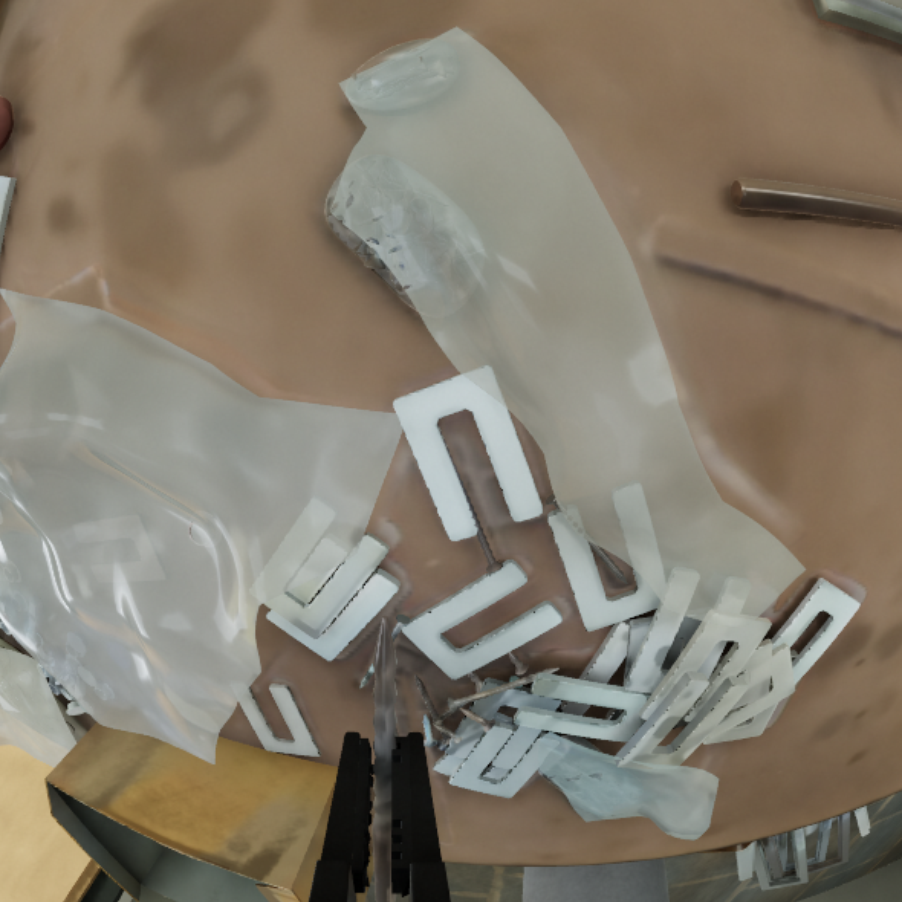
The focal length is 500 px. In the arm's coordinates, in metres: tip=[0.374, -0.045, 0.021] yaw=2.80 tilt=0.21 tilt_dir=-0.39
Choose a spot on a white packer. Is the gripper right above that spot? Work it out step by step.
White packer: pixel (503, 459)
Going straight down, the gripper lands at: (428, 599)
Offset right in the image ≈ 0.022 m
Offset up in the image ≈ 0.057 m
Image right, in the arm's axes = (cos(yaw), sin(yaw)) = (cos(2.80), sin(2.80)) = (-0.942, 0.335)
Image up, in the arm's axes = (-sin(yaw), cos(yaw)) = (-0.335, -0.942)
Move = offset right × image right + offset up × image up = 0.022 × (-0.942, 0.335) + 0.057 × (-0.335, -0.942) = (-0.040, -0.046) m
Target = tip + move = (0.374, -0.045) + (-0.040, -0.046) = (0.334, -0.091) m
Length of the move = √((-0.040)² + (-0.046)²) = 0.061 m
Lined up (within 0.02 m)? 0.061 ≥ 0.02, so no
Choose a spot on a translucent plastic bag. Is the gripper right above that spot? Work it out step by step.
Translucent plastic bag: pixel (98, 479)
Going straight down, the gripper lands at: (428, 599)
Offset right in the image ≈ -0.132 m
Offset up in the image ≈ 0.038 m
Image right, in the arm's axes = (cos(yaw), sin(yaw)) = (cos(2.80), sin(2.80)) = (-0.942, 0.335)
Image up, in the arm's axes = (-sin(yaw), cos(yaw)) = (-0.335, -0.942)
Move = offset right × image right + offset up × image up = -0.132 × (-0.942, 0.335) + 0.038 × (-0.335, -0.942) = (0.112, -0.080) m
Target = tip + move = (0.374, -0.045) + (0.112, -0.080) = (0.486, -0.125) m
Length of the move = √(0.112² + (-0.080)²) = 0.138 m
Lined up (within 0.02 m)? 0.138 ≥ 0.02, so no
